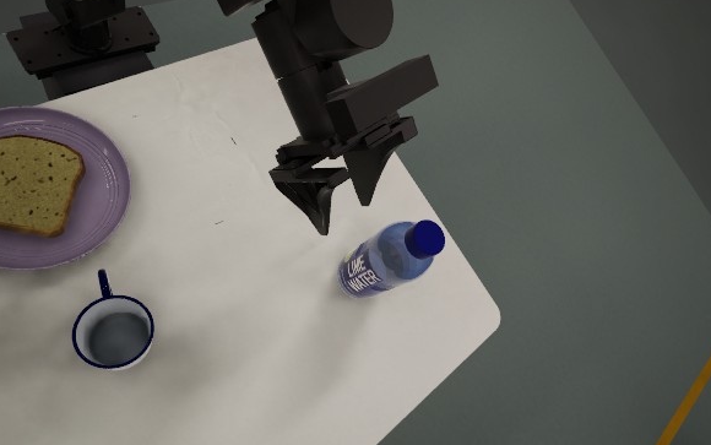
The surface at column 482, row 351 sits 1.657 m from the camera.
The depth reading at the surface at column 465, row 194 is 1.856 m.
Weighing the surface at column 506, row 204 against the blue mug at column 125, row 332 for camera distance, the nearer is the blue mug at column 125, row 332.
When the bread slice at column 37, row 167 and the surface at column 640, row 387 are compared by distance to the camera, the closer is the bread slice at column 37, row 167.
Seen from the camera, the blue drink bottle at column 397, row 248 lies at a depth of 0.520 m.
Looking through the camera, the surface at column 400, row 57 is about 1.952 m away.
